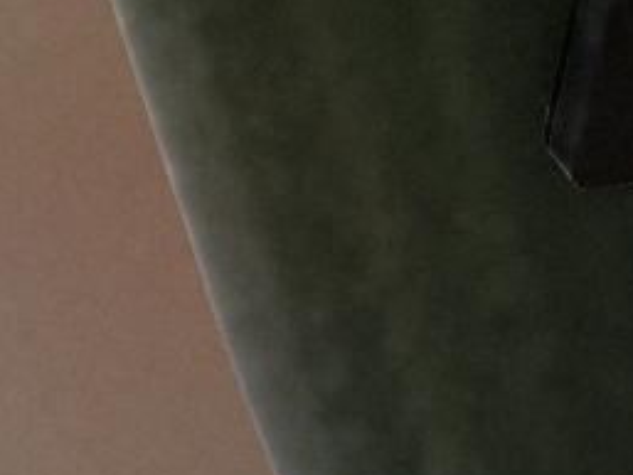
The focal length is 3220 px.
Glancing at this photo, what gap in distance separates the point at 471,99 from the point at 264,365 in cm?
6.4

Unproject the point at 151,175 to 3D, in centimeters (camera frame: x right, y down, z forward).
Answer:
(-3.5, -1.3, 68.1)

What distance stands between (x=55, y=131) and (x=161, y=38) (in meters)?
0.371

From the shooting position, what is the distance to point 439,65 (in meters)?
0.307

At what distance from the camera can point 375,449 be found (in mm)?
357

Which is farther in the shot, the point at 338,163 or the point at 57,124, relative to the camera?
the point at 57,124

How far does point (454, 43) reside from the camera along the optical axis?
0.999ft

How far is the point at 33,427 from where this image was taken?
643 millimetres

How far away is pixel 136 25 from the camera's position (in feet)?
1.091

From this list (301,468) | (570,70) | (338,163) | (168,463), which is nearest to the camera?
(570,70)

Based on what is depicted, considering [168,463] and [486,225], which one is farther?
[168,463]

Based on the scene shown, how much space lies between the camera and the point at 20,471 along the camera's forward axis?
63.6cm

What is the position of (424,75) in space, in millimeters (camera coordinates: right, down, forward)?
(10, -16, 308)

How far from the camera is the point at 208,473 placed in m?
0.625

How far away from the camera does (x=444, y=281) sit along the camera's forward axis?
330 millimetres

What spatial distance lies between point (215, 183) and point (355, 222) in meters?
0.020

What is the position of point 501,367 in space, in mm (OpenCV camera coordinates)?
(19, 14, 338)

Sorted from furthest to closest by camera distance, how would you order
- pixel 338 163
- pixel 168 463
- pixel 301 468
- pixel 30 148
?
1. pixel 30 148
2. pixel 168 463
3. pixel 301 468
4. pixel 338 163

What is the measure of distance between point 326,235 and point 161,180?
35.0 centimetres

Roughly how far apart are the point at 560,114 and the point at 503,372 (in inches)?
1.68

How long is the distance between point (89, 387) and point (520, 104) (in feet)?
1.133

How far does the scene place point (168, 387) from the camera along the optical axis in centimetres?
64.1

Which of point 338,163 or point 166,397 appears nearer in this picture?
point 338,163
